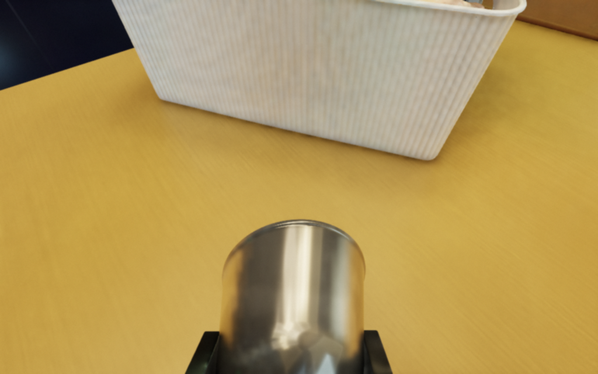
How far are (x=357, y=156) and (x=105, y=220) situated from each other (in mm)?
264

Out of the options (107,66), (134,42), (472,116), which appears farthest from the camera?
(107,66)

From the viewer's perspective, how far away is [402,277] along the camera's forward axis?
278 mm

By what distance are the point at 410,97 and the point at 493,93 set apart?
0.210m

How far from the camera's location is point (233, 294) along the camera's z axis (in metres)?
0.138

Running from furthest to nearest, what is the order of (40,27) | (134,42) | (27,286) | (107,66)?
(40,27) > (107,66) > (134,42) > (27,286)

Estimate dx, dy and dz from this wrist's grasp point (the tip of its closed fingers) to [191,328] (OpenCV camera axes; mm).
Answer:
(-79, 36, 100)

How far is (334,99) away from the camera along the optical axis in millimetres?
331

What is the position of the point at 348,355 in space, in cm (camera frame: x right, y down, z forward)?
(1.8, 6.2, 12.0)

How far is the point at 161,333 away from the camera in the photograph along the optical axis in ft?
0.822

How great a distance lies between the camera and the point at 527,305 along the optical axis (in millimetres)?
263

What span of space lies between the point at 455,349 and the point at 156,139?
1.185ft

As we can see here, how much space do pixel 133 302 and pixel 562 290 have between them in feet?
1.153

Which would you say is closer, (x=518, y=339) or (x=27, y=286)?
(x=518, y=339)

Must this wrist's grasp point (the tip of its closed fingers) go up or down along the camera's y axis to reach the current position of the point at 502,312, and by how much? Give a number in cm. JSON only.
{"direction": "down", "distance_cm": 2.7}

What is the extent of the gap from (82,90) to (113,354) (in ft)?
1.181

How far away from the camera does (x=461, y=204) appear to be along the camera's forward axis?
0.325 meters

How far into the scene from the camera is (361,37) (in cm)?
27.4

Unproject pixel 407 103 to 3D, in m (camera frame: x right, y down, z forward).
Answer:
(0.102, -0.079, 0.309)

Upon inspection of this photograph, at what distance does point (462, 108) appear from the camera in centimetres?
30.6

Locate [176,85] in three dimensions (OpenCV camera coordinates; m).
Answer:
(-0.147, -0.122, 0.395)

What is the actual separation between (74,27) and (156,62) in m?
1.606

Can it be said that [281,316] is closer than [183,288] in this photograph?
Yes

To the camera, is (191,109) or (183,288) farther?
(191,109)

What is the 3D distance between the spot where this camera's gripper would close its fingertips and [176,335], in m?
0.138

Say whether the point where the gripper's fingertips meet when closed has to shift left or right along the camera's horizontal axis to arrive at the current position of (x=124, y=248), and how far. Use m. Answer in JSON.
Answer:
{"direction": "left", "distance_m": 0.154}

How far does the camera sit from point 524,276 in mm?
278
